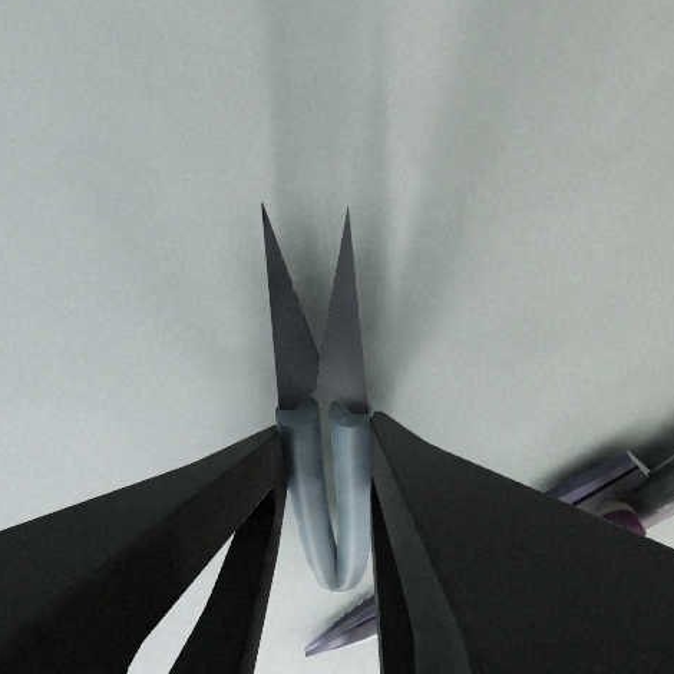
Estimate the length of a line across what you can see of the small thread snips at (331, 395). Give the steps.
Physical size ≈ 1.8 cm
Endpoints: (278, 399), (366, 393)
Apparent size = sqrt((366 - 278)^2 + (399 - 393)^2) = 88 px
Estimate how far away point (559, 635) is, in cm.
1.9
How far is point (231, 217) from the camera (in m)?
0.077
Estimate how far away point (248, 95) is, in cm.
6.6
